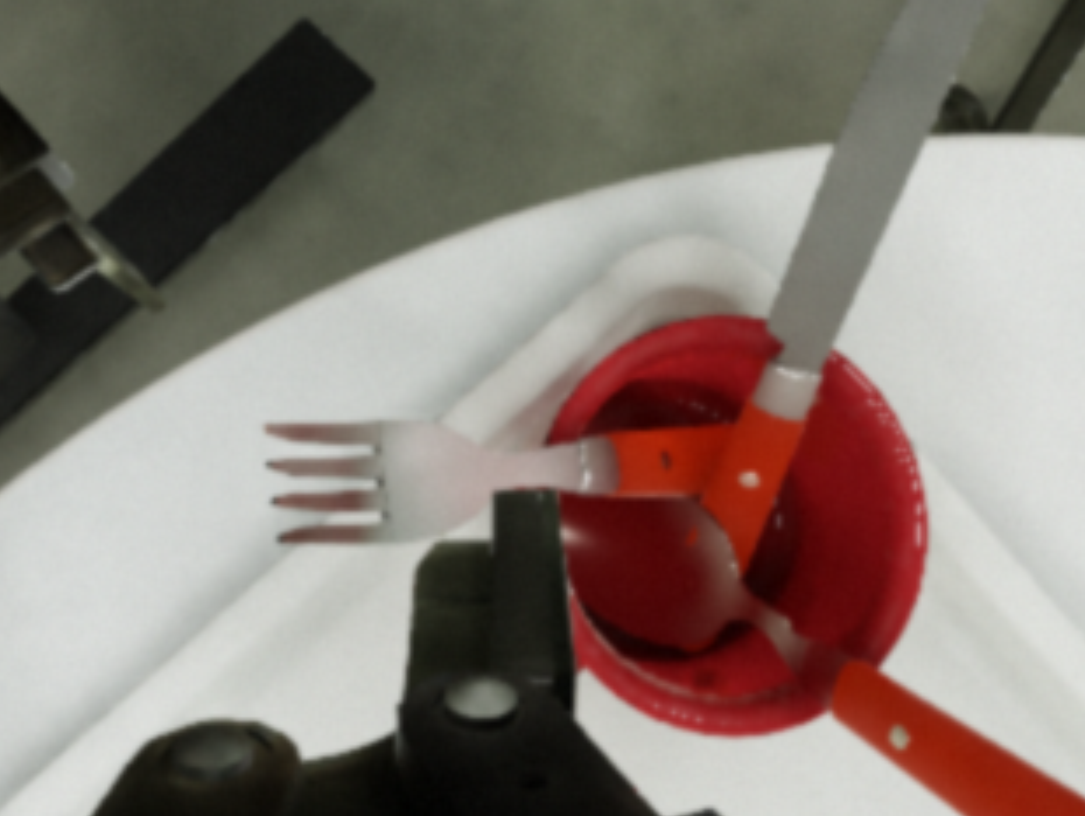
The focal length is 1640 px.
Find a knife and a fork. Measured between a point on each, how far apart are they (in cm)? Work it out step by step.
Knife: pixel (915, 36), depth ≈ 31.2 cm
Fork: pixel (435, 478), depth ≈ 32.6 cm
Offset in the image plane ≈ 12.5 cm
Depth offset = 32.6 − 31.2 = 1.4 cm
Straight-line distance = √(offset in the image plane² + depth offset²) = √(12.5² + 1.4²) = 12.6 cm
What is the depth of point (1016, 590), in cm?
42.8
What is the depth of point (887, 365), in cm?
45.6
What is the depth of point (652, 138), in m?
1.21
